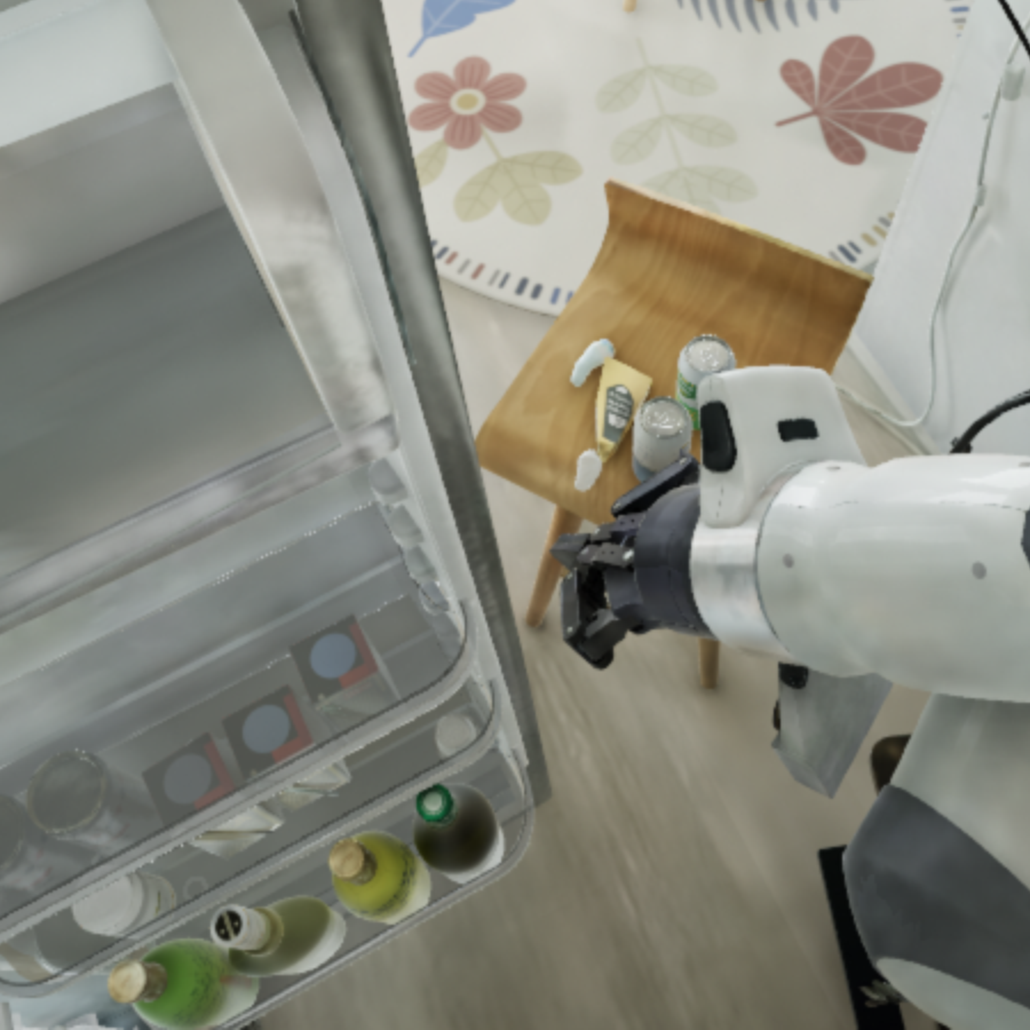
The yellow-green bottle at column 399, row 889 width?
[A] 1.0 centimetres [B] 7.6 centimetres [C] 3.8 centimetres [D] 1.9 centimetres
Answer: [B] 7.6 centimetres
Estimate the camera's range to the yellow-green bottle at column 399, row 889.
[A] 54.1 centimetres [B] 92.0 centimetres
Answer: [B] 92.0 centimetres
